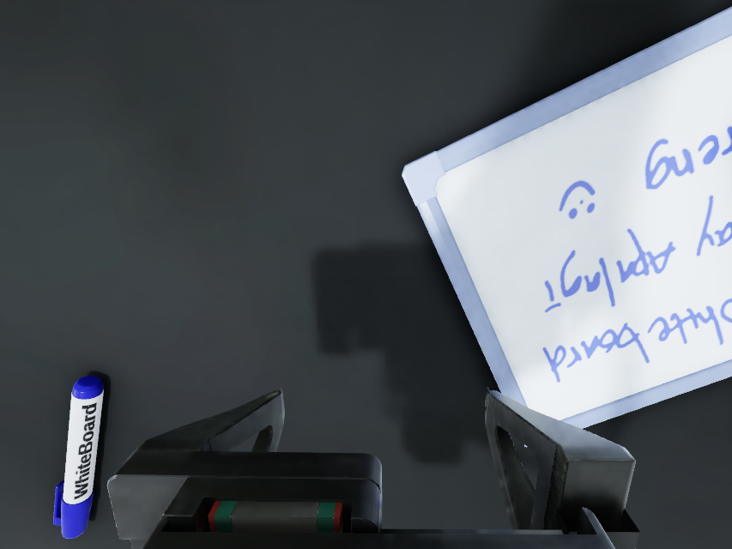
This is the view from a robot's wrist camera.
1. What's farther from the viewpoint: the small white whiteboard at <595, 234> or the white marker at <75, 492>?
the white marker
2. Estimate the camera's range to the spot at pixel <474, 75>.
about 0.198 m
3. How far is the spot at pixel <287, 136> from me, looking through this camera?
about 0.214 m
